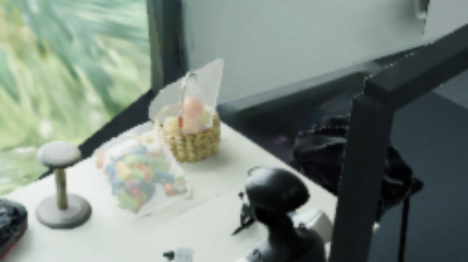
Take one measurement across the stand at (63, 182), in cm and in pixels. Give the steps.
Physical span ≈ 25.9 cm
Edges: (63, 142), (63, 230)
Span in pixels = 230 − 142 = 88 px
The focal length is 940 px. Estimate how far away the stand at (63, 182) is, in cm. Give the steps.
Depth = focal length × physical span / span in pixels = 940 × 25.9 / 88 = 276.7 cm
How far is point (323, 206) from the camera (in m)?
2.813
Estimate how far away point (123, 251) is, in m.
2.663
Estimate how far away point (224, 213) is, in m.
2.793
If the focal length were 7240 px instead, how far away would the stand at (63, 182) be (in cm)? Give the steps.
Depth = focal length × physical span / span in pixels = 7240 × 25.9 / 88 = 2130.9 cm
